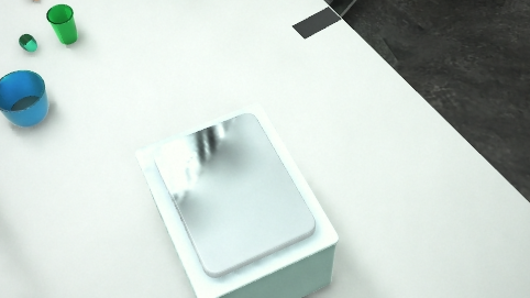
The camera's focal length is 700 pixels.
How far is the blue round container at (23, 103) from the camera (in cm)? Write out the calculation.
Real size ≈ 12.1 cm
Edge pixels: (4, 75), (43, 119)
Size in pixels = sqrt((43 - 4)^2 + (119 - 75)^2) = 59 px
Depth = focal length * real size / size in pixels = 700 * 12.1 / 59 = 143.6 cm
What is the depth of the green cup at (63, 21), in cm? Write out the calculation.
Real size ≈ 9.4 cm
Edge pixels: (54, 5), (75, 41)
Size in pixels = sqrt((75 - 54)^2 + (41 - 5)^2) = 42 px
Depth = focal length * real size / size in pixels = 700 * 9.4 / 42 = 156.7 cm
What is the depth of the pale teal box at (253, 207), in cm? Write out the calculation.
Real size ≈ 24.5 cm
Edge pixels: (171, 243), (308, 185)
Size in pixels = sqrt((308 - 171)^2 + (243 - 185)^2) = 149 px
Depth = focal length * real size / size in pixels = 700 * 24.5 / 149 = 115.1 cm
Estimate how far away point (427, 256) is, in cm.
128.9
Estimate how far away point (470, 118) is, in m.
2.406
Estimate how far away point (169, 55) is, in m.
1.583
